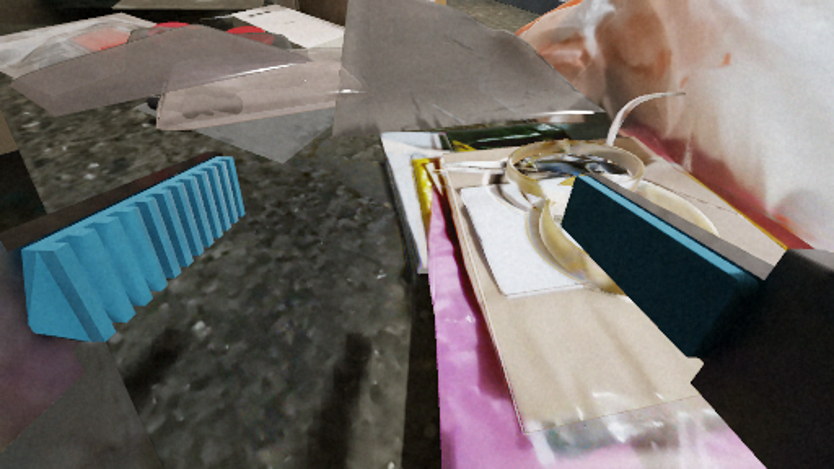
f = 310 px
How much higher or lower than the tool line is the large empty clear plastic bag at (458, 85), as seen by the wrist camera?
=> up: 1.3 centimetres
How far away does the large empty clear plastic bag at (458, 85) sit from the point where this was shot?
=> 33.0 centimetres
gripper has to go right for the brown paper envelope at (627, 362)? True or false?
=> true
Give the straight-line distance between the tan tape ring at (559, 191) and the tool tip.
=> 15.6 centimetres
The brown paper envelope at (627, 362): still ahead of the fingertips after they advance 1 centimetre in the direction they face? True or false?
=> true
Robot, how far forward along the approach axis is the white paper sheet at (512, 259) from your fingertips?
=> 8.6 centimetres
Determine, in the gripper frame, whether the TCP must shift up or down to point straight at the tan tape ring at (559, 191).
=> down
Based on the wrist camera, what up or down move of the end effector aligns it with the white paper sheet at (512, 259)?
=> down: 7.9 centimetres
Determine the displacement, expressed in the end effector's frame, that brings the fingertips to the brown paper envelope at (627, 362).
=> right: 10.8 centimetres, down: 9.8 centimetres, forward: 2.1 centimetres
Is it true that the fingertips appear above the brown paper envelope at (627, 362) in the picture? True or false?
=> true
